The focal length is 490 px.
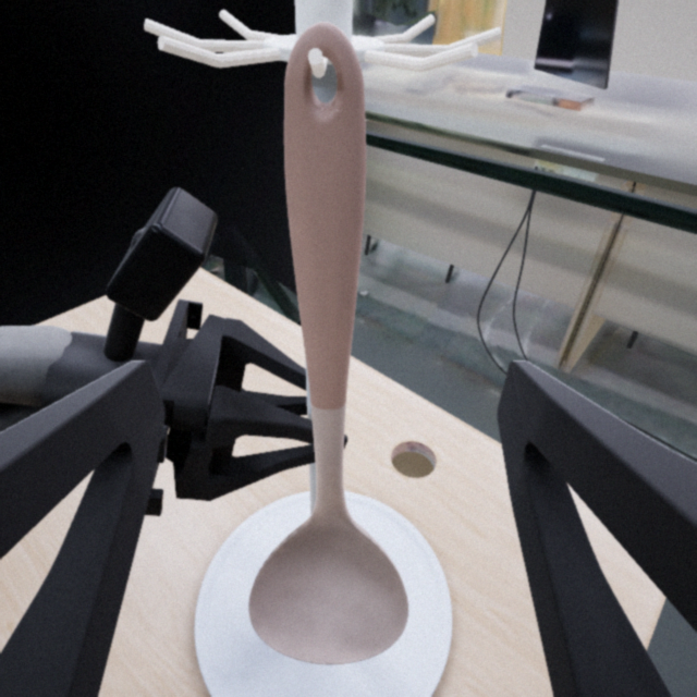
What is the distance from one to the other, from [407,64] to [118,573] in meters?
0.147

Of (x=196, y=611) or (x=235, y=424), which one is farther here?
(x=196, y=611)

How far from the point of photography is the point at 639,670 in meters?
0.067

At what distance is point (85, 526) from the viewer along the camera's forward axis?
76mm

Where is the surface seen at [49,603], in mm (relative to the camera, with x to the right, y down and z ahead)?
(-43, 37, 71)

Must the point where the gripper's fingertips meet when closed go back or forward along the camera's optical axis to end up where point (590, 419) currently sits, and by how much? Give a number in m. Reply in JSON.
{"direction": "back", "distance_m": 0.029}

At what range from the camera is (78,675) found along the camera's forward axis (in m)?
0.068

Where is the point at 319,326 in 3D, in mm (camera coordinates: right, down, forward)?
(-10, -8, 172)

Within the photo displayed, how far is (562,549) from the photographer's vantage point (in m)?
0.074

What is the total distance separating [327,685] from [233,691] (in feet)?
0.227

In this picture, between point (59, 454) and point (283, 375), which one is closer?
point (59, 454)

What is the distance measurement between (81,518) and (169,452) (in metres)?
0.203

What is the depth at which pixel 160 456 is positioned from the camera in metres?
0.209

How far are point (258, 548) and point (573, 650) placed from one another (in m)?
0.417

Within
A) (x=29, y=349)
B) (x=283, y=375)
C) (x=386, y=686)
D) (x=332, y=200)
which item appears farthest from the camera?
(x=386, y=686)

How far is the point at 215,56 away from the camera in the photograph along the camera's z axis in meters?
0.139

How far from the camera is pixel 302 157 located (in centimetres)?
13.8

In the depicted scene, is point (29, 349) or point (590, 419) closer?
point (590, 419)

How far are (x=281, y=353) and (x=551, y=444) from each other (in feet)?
0.711

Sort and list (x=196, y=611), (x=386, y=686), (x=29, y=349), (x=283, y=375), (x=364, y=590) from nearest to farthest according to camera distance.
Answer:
1. (x=29, y=349)
2. (x=283, y=375)
3. (x=364, y=590)
4. (x=386, y=686)
5. (x=196, y=611)

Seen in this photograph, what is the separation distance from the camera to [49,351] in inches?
8.77

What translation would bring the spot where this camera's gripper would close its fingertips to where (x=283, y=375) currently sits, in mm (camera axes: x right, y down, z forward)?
(-33, 8, 183)

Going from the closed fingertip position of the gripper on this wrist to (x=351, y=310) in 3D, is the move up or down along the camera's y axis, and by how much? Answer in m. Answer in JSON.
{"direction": "up", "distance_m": 0.020}

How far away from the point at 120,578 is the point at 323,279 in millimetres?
105

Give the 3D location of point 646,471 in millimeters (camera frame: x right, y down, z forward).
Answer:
(32, 13, 51)

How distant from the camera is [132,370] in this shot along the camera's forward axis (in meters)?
0.081

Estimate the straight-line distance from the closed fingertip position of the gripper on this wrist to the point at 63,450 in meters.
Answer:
0.045
